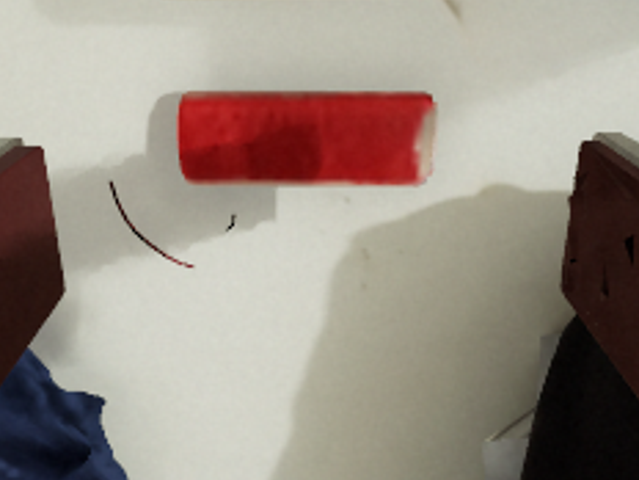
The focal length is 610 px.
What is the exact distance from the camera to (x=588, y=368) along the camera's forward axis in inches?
4.63

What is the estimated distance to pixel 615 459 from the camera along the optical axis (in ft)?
0.369

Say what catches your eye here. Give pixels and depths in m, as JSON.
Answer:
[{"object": "red thread spool", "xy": [287, 128], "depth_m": 0.117}]

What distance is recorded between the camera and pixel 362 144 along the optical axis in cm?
11.9

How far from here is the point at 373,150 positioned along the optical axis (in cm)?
11.9

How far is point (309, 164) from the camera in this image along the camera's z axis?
12.0 cm

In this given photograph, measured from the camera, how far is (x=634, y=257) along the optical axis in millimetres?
65
